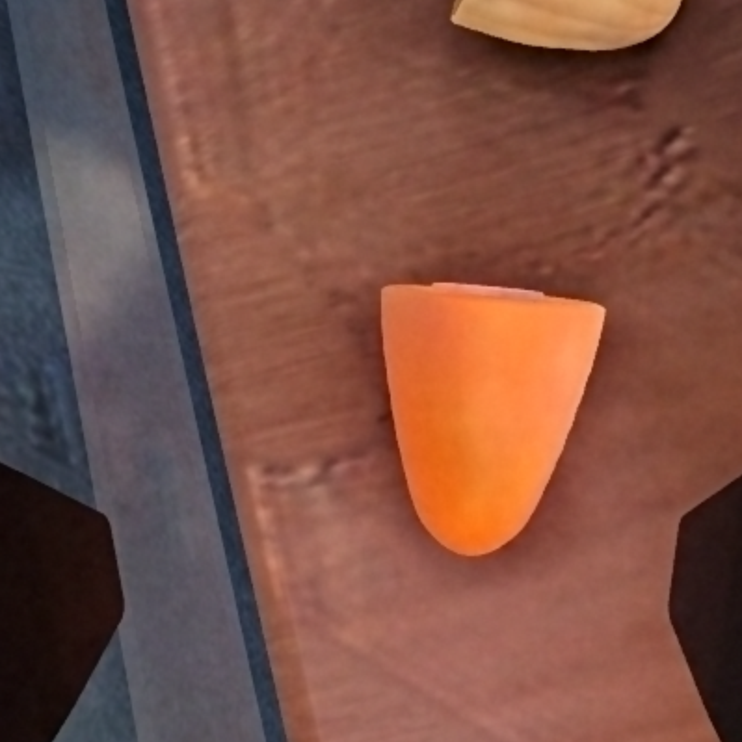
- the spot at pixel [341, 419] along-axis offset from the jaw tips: 7 centimeters
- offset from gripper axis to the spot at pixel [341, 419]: Left by 1 centimeter / down by 2 centimeters
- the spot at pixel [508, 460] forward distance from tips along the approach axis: 4 centimeters
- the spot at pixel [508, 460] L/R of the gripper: Right
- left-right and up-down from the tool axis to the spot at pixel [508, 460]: Right by 1 centimeter, then down by 1 centimeter
